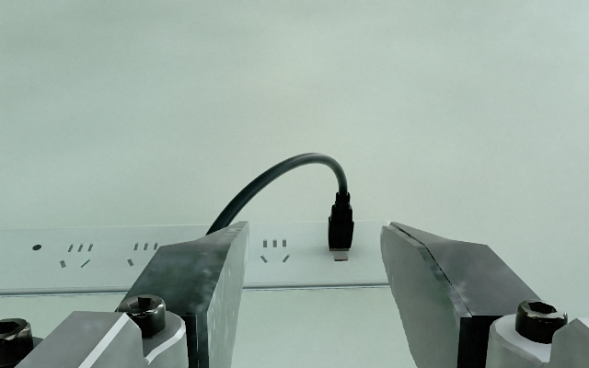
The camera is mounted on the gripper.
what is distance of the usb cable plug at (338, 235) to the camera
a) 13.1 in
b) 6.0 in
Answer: a
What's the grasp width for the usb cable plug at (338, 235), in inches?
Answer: 0.6 in
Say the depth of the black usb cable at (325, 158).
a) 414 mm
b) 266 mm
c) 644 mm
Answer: b
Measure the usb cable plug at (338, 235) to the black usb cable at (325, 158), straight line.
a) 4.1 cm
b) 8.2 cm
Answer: b
